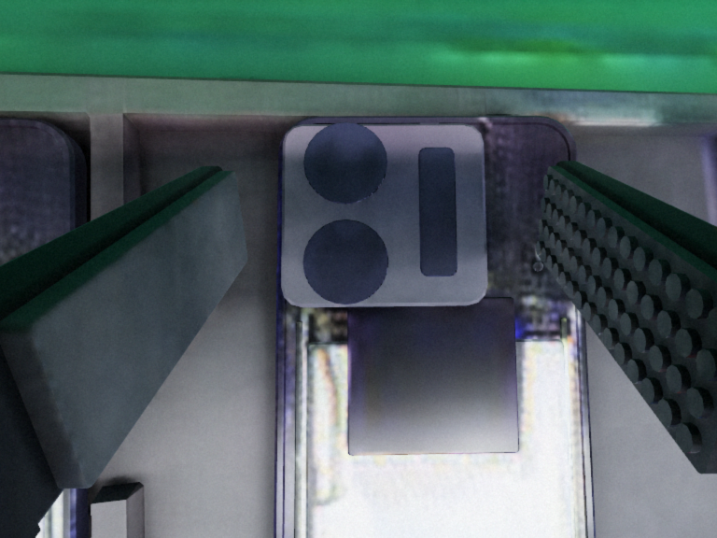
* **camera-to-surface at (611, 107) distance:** 14 cm.
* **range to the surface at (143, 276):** 6 cm.
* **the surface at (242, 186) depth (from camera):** 13 cm.
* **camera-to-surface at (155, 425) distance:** 12 cm.
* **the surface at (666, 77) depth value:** 17 cm.
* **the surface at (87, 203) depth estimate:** 13 cm.
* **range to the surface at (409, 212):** 12 cm.
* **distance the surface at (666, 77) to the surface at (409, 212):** 13 cm.
